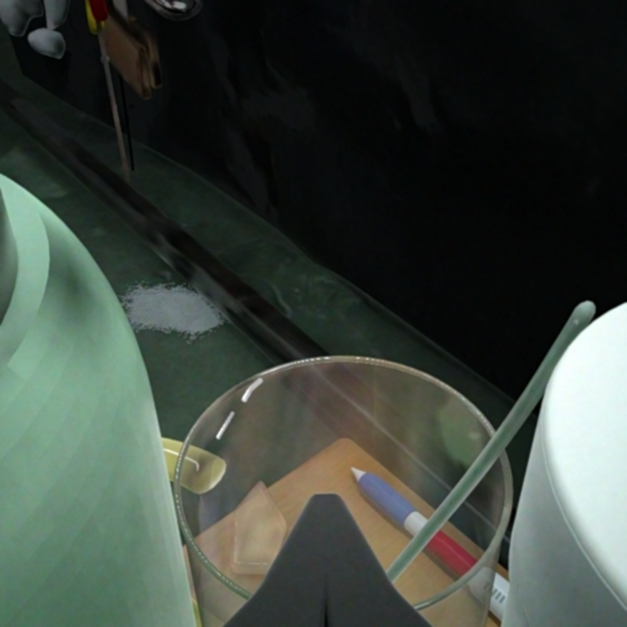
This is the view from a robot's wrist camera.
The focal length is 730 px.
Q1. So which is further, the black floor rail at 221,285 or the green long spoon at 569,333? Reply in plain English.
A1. Checking the black floor rail at 221,285 against the green long spoon at 569,333, the farther from the camera turns out to be the black floor rail.

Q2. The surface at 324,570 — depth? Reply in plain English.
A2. Looking through the camera, the surface at 324,570 is about 8.2 cm away.

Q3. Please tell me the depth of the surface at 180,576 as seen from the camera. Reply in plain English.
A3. The surface at 180,576 appears at a camera distance of 9.7 cm.

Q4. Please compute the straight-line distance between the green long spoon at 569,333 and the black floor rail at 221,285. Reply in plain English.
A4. Going straight from the green long spoon at 569,333 to the black floor rail at 221,285 covers 99.5 cm.

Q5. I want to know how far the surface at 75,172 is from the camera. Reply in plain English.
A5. Relative to the camera, the surface at 75,172 sits at a depth of 144.8 cm.

